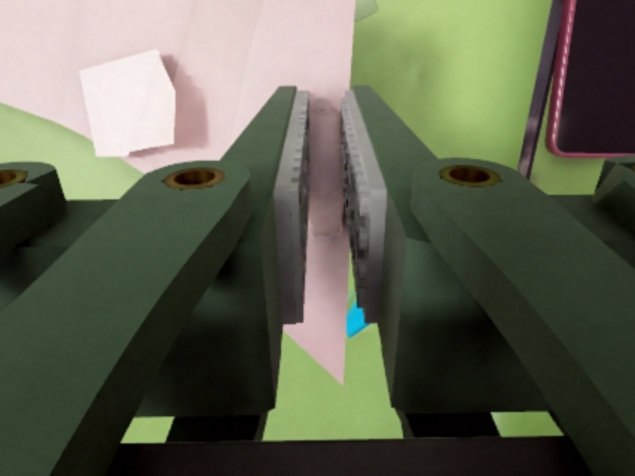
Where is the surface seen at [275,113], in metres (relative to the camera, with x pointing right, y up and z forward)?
(-0.008, 0.024, 0.087)

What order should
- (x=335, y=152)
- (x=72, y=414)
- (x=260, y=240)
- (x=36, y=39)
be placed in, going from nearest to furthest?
(x=72, y=414) → (x=260, y=240) → (x=335, y=152) → (x=36, y=39)

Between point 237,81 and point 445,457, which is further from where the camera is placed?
point 237,81

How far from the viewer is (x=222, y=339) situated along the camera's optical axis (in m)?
0.047

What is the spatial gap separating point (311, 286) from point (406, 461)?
0.114m

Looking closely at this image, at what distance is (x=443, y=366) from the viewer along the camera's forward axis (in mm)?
49

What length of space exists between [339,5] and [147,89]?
0.110 meters

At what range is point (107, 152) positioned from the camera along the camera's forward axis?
0.209m

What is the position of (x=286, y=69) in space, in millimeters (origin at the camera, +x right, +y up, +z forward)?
(-9, 49, 129)

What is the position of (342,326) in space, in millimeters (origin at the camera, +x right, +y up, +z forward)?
(8, -27, 132)

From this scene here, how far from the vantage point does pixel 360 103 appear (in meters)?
0.095

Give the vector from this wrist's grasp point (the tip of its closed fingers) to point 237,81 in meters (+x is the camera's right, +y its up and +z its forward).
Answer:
(-0.029, 0.025, 0.031)

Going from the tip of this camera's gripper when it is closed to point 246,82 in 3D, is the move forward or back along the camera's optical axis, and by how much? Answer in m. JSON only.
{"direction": "forward", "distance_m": 0.025}

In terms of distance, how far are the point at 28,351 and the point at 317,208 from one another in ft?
0.308

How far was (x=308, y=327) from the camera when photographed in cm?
14.0

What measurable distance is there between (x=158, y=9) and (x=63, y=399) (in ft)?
0.720

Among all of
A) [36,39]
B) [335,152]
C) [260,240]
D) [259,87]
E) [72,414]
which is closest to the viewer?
[72,414]

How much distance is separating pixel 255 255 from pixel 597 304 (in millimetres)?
29

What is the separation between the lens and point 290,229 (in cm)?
5.8

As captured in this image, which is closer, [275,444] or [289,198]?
[275,444]

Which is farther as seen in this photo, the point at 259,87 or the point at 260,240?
the point at 259,87

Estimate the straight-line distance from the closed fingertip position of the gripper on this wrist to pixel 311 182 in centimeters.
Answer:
1.5

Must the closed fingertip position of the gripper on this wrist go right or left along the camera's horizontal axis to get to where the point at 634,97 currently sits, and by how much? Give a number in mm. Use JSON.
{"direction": "right", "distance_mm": 175}

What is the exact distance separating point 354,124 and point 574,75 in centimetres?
21.7

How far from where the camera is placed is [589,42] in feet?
0.772

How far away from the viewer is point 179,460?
23 mm

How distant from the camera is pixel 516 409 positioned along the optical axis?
0.173ft
